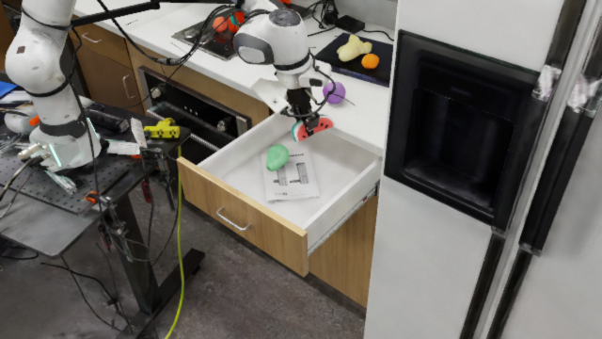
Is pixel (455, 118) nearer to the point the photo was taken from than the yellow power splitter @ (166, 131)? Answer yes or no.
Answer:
Yes
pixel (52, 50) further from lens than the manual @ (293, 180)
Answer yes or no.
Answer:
No
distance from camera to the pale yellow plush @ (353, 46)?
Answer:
1.67 m
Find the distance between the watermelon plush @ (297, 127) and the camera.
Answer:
1.39 m
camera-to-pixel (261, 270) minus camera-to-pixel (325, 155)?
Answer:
0.57 m
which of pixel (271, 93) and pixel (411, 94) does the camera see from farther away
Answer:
Pixel (271, 93)
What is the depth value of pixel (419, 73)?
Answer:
0.99 m
